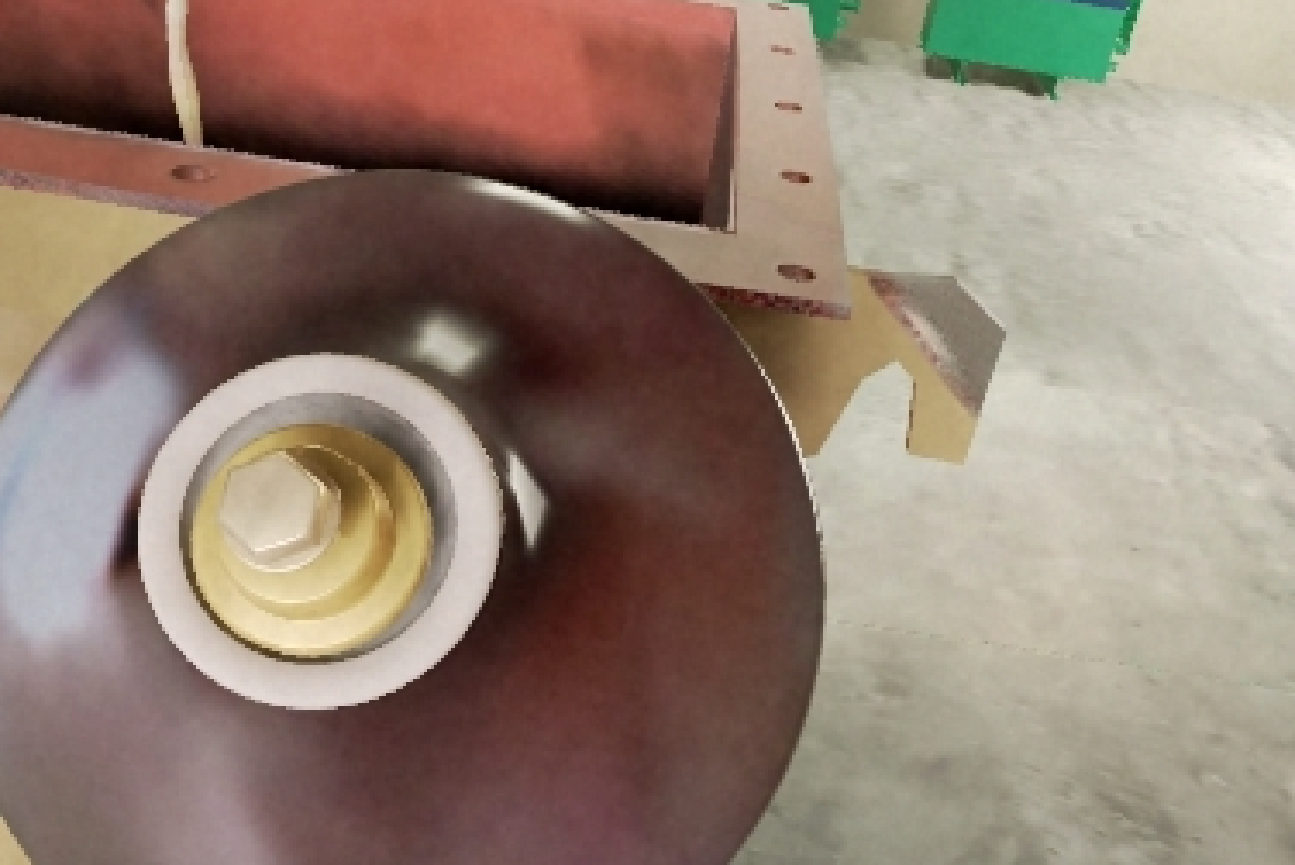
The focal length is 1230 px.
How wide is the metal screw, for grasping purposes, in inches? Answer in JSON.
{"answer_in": 0.5}
